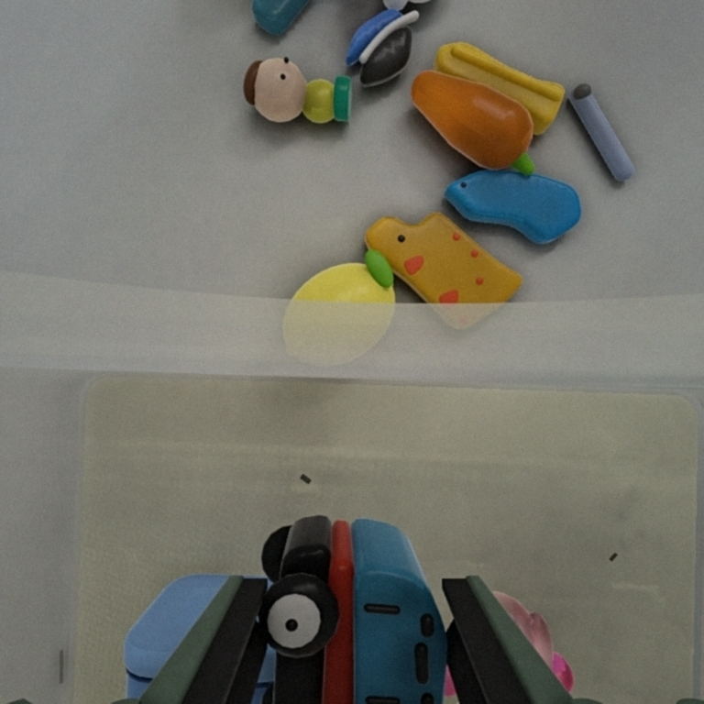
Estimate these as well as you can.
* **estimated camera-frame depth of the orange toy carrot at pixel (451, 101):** 7.6 in.
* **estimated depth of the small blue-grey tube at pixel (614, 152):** 8.2 in.
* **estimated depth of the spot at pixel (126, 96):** 8.7 in.
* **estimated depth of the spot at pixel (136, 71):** 8.7 in.
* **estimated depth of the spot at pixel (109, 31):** 8.8 in.
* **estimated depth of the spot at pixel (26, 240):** 8.7 in.
